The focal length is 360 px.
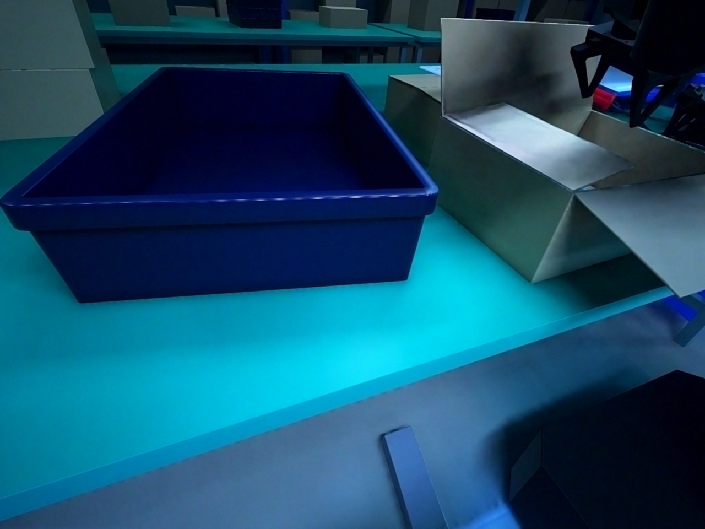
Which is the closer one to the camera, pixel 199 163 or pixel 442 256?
pixel 442 256

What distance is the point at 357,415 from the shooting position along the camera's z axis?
1066mm

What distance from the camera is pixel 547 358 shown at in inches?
50.25

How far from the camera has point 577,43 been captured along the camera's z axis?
600 millimetres

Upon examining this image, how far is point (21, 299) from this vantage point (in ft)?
1.260

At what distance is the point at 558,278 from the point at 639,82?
0.248m

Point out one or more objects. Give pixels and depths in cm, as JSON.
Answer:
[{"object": "dark blue crate", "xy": [334, 182], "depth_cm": 63.8}]

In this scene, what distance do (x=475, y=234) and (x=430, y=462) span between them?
0.727 m

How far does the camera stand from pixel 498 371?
4.000 ft

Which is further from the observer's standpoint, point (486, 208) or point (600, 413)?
point (600, 413)

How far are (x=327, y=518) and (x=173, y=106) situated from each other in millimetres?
999

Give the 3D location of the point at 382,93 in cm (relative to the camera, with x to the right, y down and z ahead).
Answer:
(10.1, -57.1, 120.4)

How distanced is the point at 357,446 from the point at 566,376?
758 mm

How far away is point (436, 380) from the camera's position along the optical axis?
46.34 inches

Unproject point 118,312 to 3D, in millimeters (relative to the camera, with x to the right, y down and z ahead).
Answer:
(-246, 50, 378)

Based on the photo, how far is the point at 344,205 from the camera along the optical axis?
35.0cm

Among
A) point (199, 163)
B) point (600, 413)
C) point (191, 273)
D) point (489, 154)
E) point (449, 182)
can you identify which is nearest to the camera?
point (191, 273)

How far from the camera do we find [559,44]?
1.924ft
